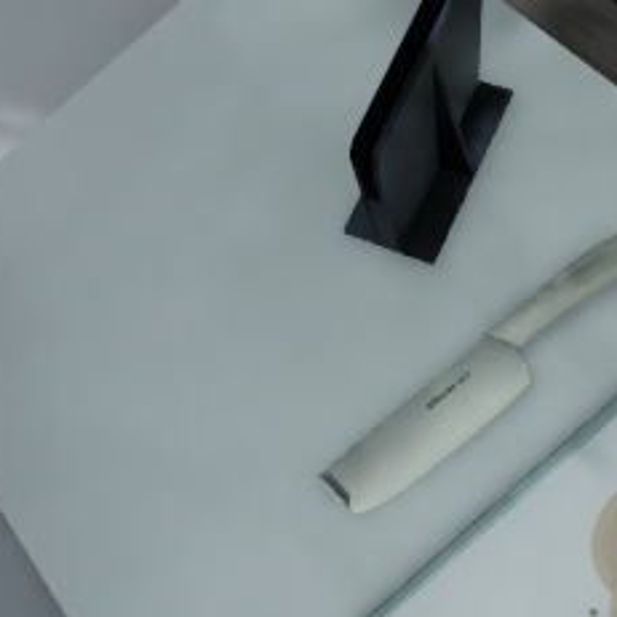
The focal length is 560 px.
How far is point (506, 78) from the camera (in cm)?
45.8
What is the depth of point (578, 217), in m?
0.42
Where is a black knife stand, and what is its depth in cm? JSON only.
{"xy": [415, 158], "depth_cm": 38.5}
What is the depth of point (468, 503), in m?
0.39
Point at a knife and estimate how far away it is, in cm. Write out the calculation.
Position in the image: (439, 409)
Edges: (474, 347), (517, 397)
Apparent span = sqrt((517 - 474)^2 + (397 - 347)^2) = 66 px
Physical span: about 4.7 cm
Depth = focal length * physical span / apparent span = 560 * 4.7 / 66 = 39.9 cm
